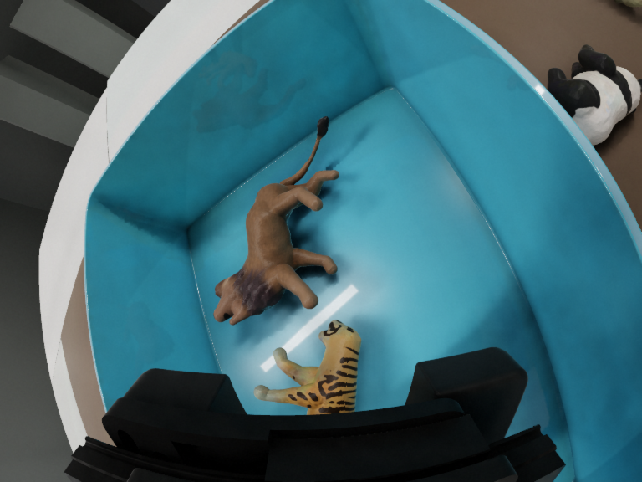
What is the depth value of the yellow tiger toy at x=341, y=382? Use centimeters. 12.5
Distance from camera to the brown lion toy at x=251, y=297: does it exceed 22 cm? No.
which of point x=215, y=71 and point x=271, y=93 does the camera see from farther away point x=271, y=93
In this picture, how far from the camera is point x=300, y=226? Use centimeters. 19.0
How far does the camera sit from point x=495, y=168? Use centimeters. 9.8
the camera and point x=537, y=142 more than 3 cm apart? Yes.
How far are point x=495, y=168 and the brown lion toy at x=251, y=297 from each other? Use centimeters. 14.1
